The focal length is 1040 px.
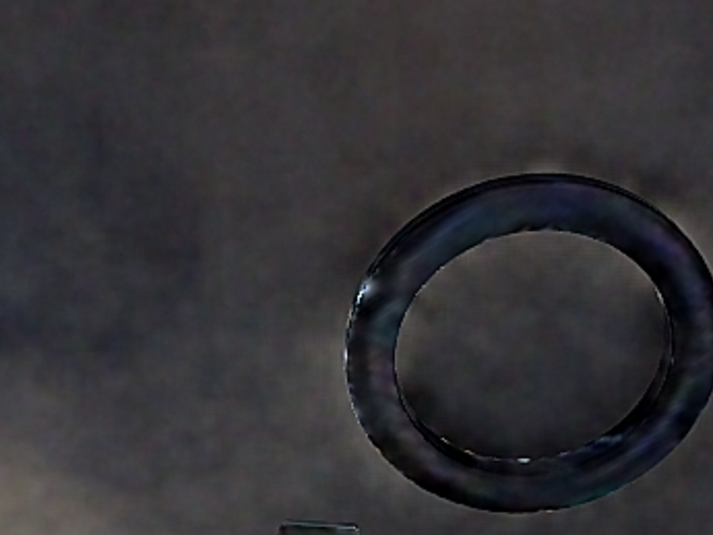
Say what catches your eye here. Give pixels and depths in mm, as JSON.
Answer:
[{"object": "black ring", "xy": [490, 486], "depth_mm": 137}]

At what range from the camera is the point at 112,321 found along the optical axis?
0.430ft

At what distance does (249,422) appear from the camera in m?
0.137

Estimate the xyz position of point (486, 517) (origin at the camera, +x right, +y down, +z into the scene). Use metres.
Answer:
(0.018, 0.035, 0.144)

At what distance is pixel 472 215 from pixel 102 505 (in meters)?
0.066

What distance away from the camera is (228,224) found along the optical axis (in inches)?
4.98

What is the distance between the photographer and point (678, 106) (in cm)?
12.2

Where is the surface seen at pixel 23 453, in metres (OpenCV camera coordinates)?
(-0.045, 0.025, 0.139)

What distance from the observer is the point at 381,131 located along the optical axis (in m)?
0.122

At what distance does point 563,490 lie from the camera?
138mm

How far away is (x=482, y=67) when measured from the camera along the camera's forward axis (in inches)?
4.71

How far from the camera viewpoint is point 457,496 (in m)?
0.138
